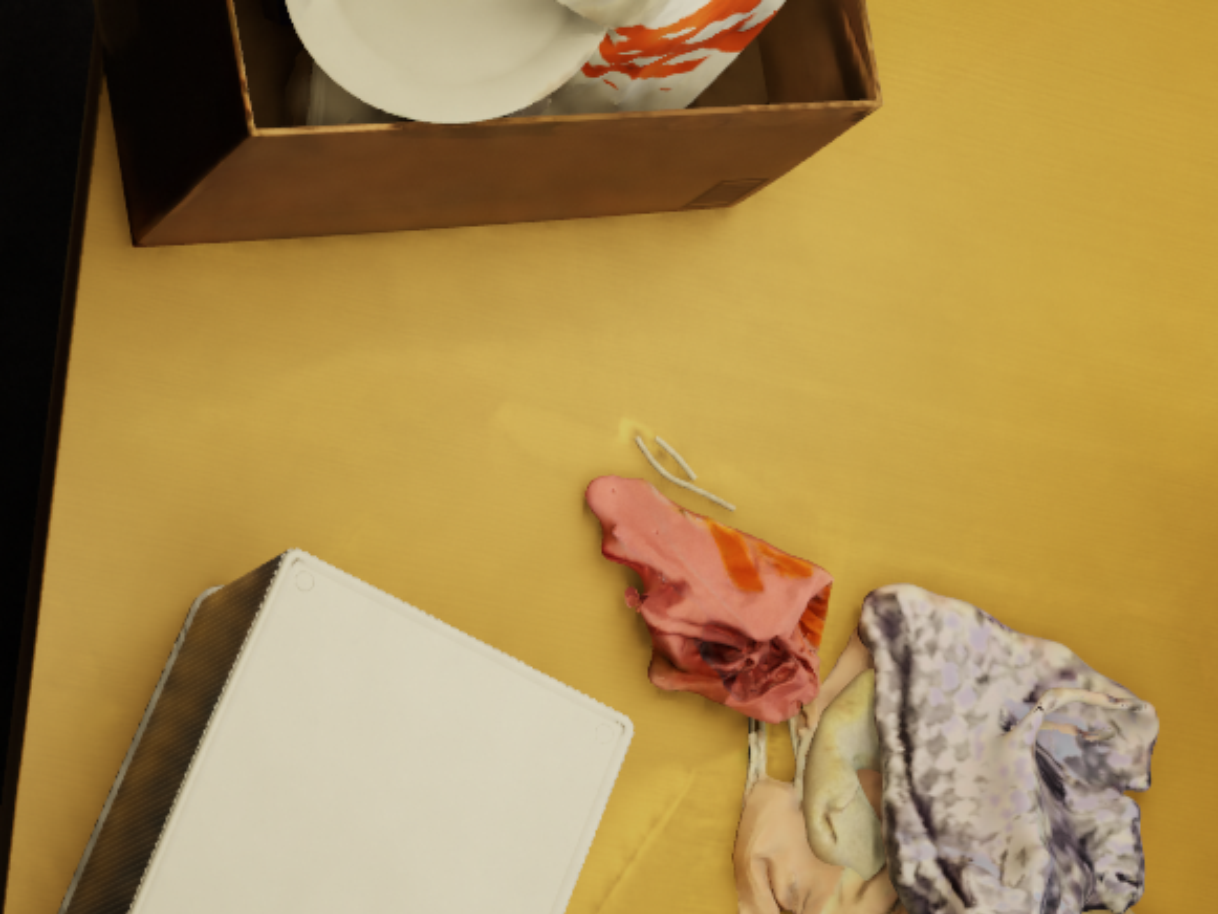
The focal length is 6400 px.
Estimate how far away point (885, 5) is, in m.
4.72
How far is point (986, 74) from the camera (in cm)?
474.4
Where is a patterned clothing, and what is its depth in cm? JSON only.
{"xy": [1019, 833], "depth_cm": 444.1}
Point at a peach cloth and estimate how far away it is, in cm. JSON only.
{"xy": [762, 841], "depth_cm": 449.0}
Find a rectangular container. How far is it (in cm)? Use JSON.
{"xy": [332, 816], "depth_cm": 422.3}
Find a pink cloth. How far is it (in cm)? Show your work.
Position in the image: (697, 592)
Edges: (660, 688), (738, 530)
Size in the image = √((738 − 660)² + (688 − 530)²) = 176 px
Actual size ≈ 12.4 cm
Depth = focal length × actual size / size in the image = 6400 × 12.4 / 176 = 450.9 cm
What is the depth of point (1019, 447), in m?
4.68
